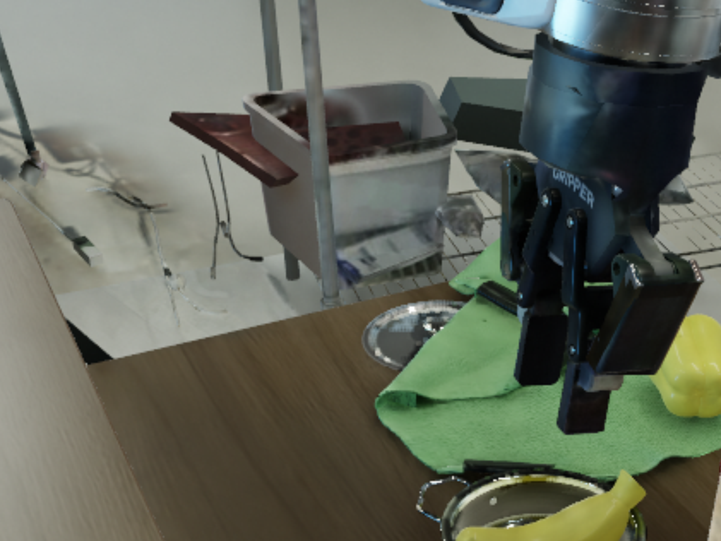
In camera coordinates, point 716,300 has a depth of 97.0 inches.
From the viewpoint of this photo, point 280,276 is 103.9 inches away.
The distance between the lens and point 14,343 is 28.6 inches.
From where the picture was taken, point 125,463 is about 24.7 inches away.
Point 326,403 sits 35.7 inches from the camera.
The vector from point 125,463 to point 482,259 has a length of 17.4 inches.
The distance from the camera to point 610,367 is 25.2 inches.
